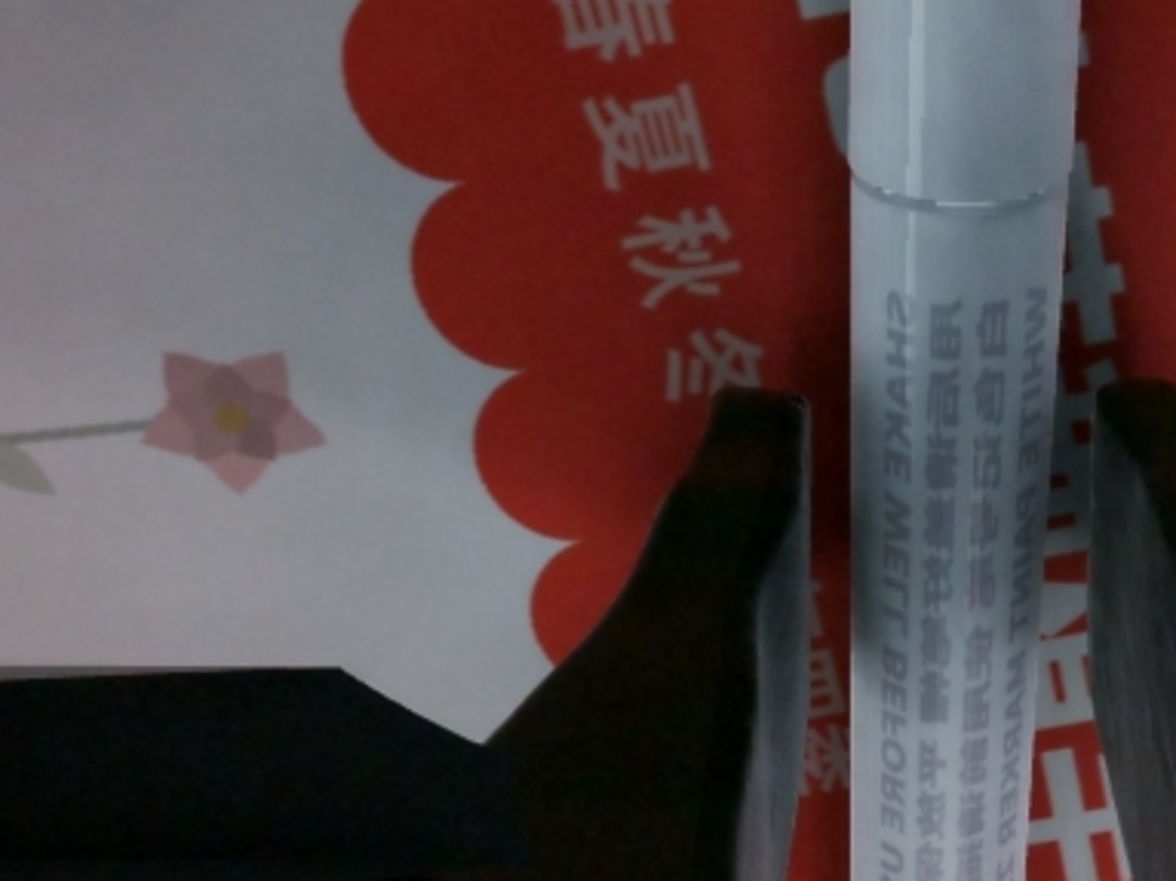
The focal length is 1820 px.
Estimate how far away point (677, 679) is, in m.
0.095
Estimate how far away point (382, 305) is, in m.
0.134
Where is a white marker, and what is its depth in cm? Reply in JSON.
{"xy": [956, 400], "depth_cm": 12.3}
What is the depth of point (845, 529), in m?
0.143
